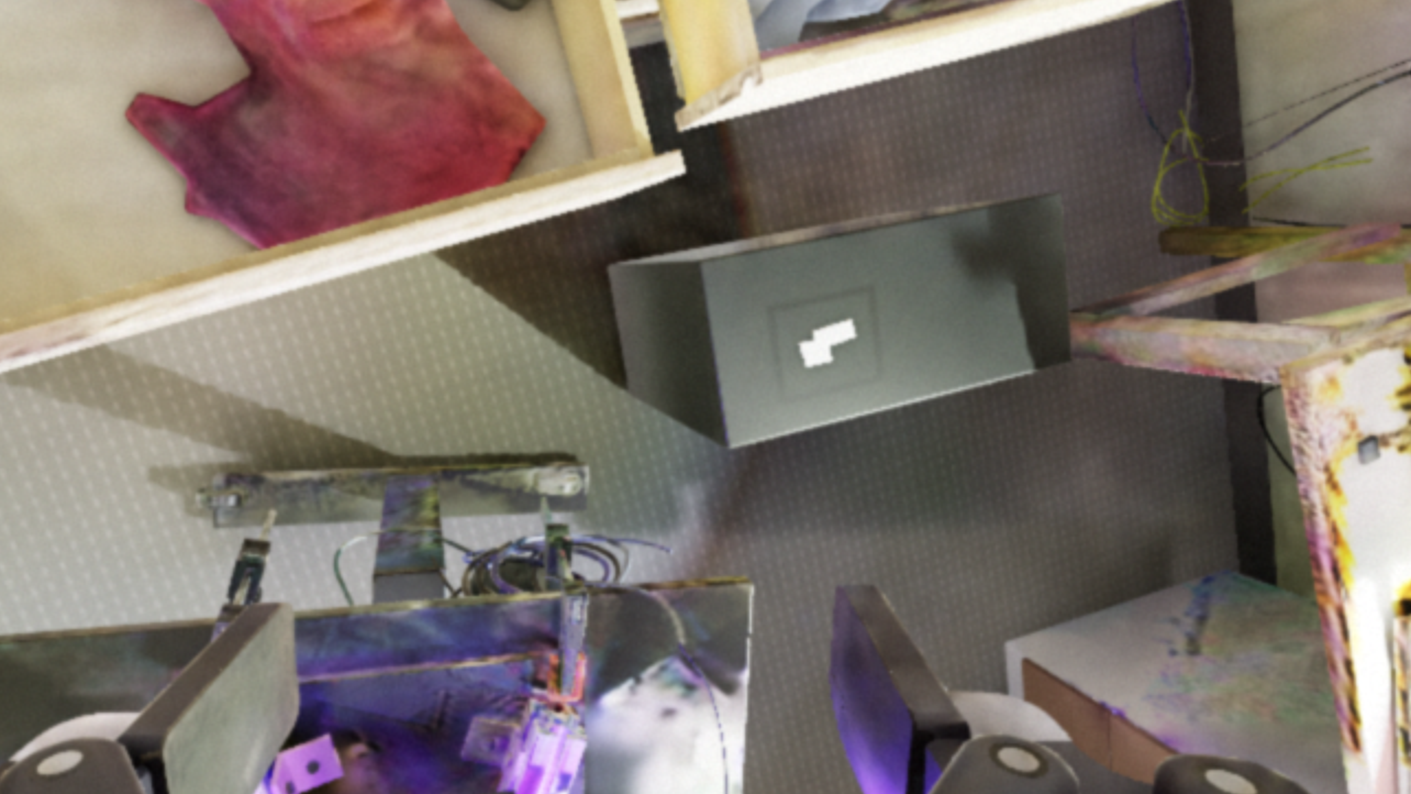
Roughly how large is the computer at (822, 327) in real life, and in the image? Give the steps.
True size ≈ 66.0 cm
Opposite edges: (624, 364), (1067, 283)
Size in the image = sqrt((1067 - 624)^2 + (364 - 283)^2) = 450 px
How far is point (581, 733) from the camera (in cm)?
56.3
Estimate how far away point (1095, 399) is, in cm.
166.1
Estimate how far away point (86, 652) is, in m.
0.513
